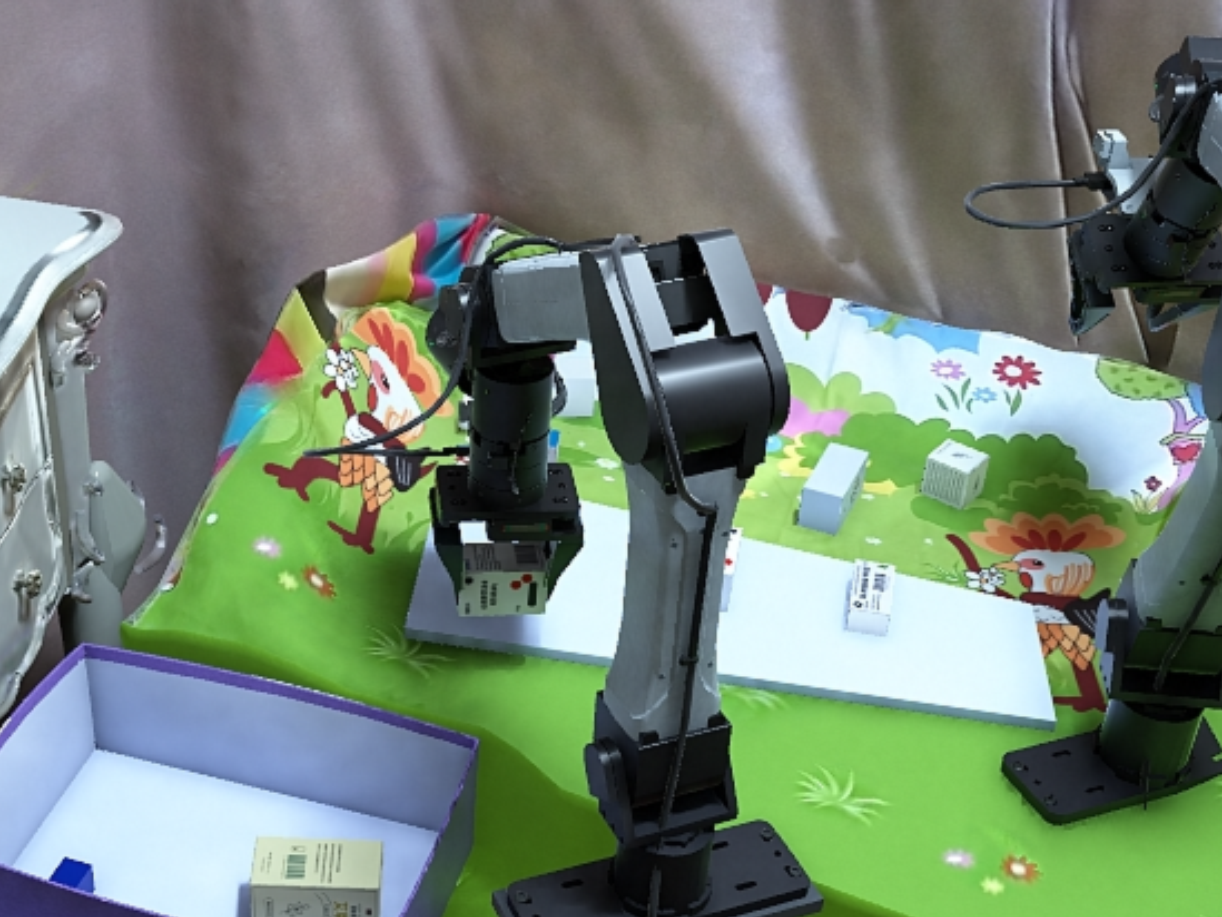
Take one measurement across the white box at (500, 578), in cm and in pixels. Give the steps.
Actual span ≈ 6.0 cm
Edge pixels: (463, 580), (542, 577)
Apparent span = √((542 - 463)² + (580 - 577)²) = 79 px
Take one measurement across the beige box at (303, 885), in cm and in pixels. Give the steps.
Actual span ≈ 9.6 cm
Edge pixels: (249, 885), (382, 885)
Apparent span = 382 - 249 = 133 px
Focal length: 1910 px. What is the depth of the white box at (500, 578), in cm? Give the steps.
Depth = focal length · actual span / apparent span = 1910 · 6.0 / 79 = 145.1 cm
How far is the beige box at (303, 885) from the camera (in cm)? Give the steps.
Depth = focal length · actual span / apparent span = 1910 · 9.6 / 133 = 137.9 cm
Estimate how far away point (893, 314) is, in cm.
184.6
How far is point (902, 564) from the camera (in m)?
1.612
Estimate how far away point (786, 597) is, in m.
1.552
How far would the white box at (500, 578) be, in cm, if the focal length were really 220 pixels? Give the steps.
Depth = focal length · actual span / apparent span = 220 · 6.0 / 79 = 16.7 cm
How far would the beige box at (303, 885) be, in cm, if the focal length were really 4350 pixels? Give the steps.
Depth = focal length · actual span / apparent span = 4350 · 9.6 / 133 = 314.0 cm
